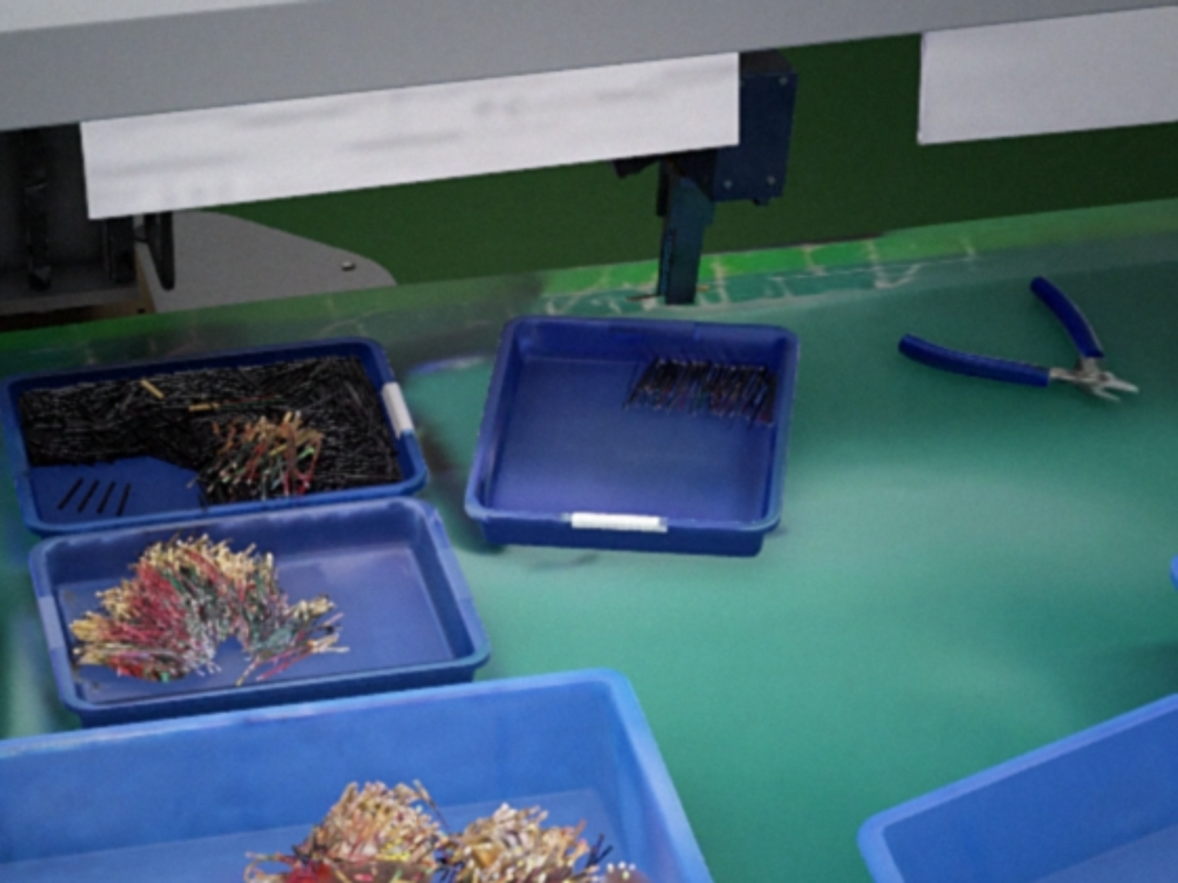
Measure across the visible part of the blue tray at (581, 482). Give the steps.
Actual size ~ 16.9 cm
Edges: (479, 426), (788, 442)
Apparent size = sqrt((788 - 479)**2 + (442 - 426)**2) = 309 px
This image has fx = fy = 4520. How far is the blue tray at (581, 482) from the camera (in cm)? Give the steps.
Distance = focal length * actual size / apparent size = 4520 * 16.9 / 309 = 247.2 cm
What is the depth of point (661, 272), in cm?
254.6
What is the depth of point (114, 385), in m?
2.512
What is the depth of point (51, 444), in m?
2.476
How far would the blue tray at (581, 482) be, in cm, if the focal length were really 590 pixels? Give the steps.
Distance = focal length * actual size / apparent size = 590 * 16.9 / 309 = 32.3 cm
